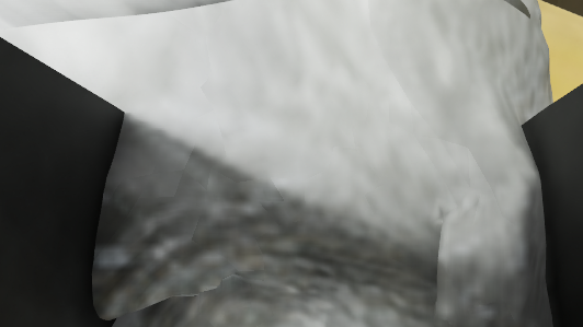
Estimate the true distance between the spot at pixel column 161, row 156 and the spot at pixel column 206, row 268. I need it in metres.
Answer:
0.015 metres
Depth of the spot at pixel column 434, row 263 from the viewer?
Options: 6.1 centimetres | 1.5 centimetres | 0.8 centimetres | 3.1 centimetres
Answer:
6.1 centimetres
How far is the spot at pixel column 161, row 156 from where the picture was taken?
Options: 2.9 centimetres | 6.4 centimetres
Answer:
6.4 centimetres
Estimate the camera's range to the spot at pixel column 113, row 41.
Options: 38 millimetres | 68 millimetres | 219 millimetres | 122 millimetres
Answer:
68 millimetres
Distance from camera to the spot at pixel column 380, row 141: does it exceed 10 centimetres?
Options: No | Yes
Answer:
No
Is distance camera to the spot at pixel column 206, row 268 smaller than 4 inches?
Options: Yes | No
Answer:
Yes
